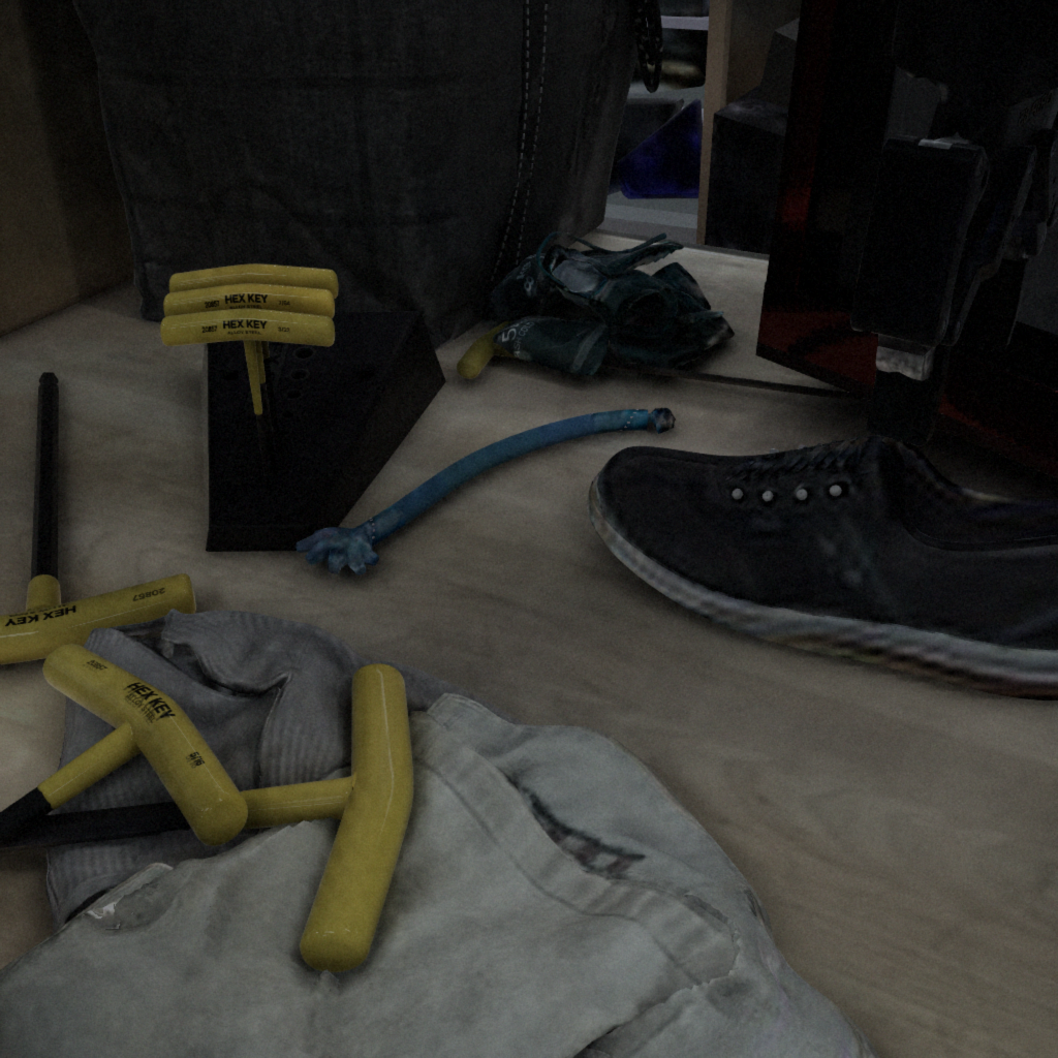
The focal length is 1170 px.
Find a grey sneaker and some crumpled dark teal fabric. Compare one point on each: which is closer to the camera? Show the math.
Grey sneaker: at (830, 516), depth ~ 48.8 cm
Crumpled dark teal fabric: at (682, 315), depth ~ 74.2 cm
Comparison: 48.8 < 74.2
Closer to the camera: grey sneaker
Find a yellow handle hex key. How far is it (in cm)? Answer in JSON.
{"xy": [382, 795], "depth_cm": 38.3}
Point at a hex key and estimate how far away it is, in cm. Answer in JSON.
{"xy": [292, 330], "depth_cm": 53.9}
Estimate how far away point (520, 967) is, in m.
0.321
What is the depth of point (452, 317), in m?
0.792
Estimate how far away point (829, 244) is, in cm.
63.0
